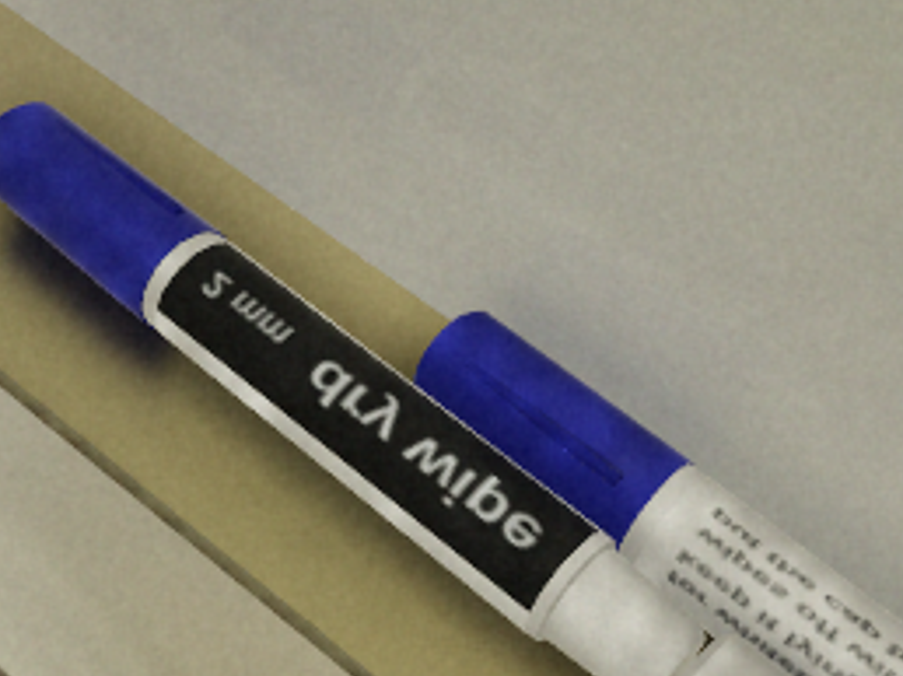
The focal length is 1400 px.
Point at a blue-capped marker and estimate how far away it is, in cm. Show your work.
Position in the image: (197, 281)
Endpoints: (384, 514), (460, 420)
Apparent size = √((460 - 384)² + (514 - 420)²) = 121 px
Real size ≈ 1.7 cm
Distance = focal length · real size / apparent size = 1400 · 1.7 / 121 = 19.7 cm
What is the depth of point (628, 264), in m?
0.191
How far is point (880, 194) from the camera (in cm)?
15.4
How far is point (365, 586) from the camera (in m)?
0.203
